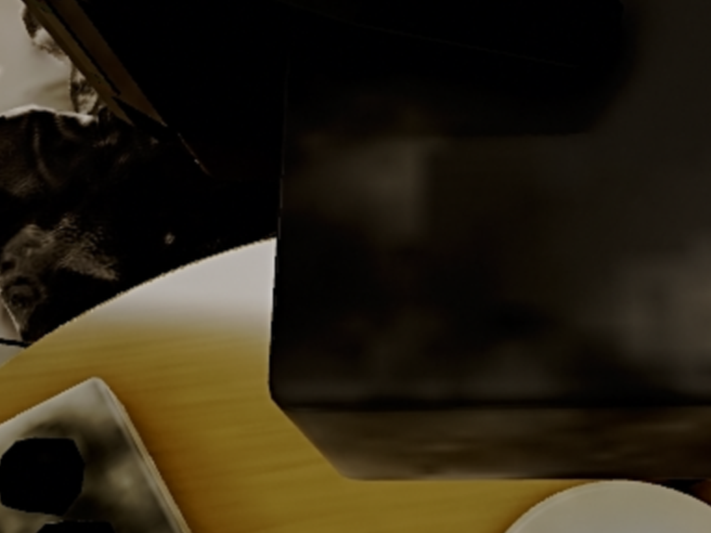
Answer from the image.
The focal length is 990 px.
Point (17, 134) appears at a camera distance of 148 centimetres.
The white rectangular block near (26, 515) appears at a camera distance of 44 centimetres.
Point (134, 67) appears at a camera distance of 18 centimetres.
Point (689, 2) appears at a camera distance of 15 centimetres.
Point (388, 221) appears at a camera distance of 14 centimetres.
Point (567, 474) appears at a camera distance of 16 centimetres.
